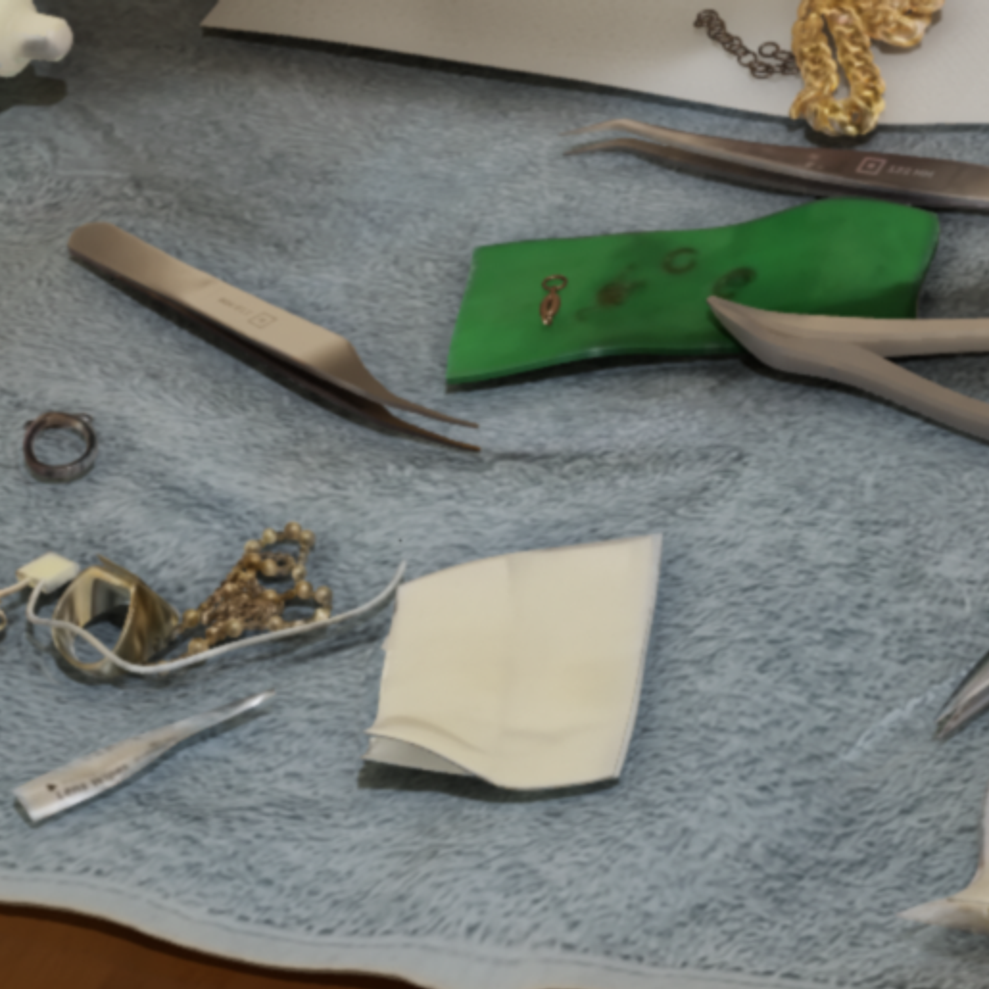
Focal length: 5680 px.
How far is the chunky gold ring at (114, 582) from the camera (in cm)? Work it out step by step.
True size ≈ 1.9 cm
Edge pixels: (70, 583), (165, 637)
Apparent size = sqrt((165 - 70)^2 + (637 - 583)^2) = 109 px
Depth = focal length * true size / apparent size = 5680 * 1.9 / 109 = 99.0 cm
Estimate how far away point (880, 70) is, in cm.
106.7
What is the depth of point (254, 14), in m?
1.12
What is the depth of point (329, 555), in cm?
99.4
